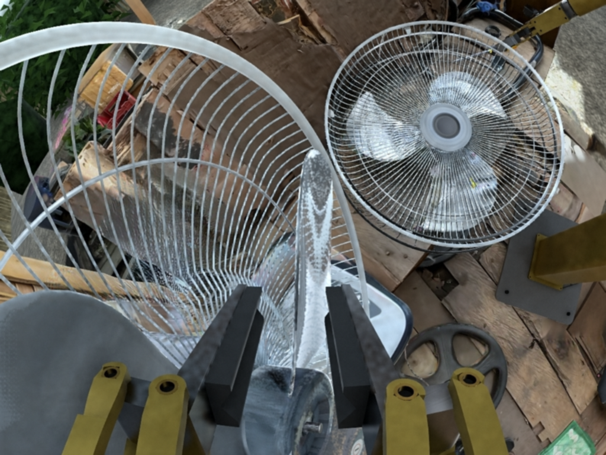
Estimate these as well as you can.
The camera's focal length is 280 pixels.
Q: Which is further into the scene, the white desk fan seen at column 379, row 311 or the black fan stand seen at column 446, row 362?
A: The black fan stand.
Q: Which is further into the scene, the spot at pixel column 458, row 365 or the spot at pixel column 350, row 316?
A: The spot at pixel column 458, row 365.
Q: Which is further into the scene, the spot at pixel column 485, row 22 or the spot at pixel column 366, row 382?
A: The spot at pixel column 485, row 22.
Q: Which is further into the scene, the spot at pixel column 37, row 278 or the spot at pixel column 395, row 231?
A: The spot at pixel column 395, row 231.
Q: I'd like to know the distance between the black fan stand seen at column 446, row 362 and the spot at pixel column 366, row 382. (in cm)
A: Roughly 107.8 centimeters.
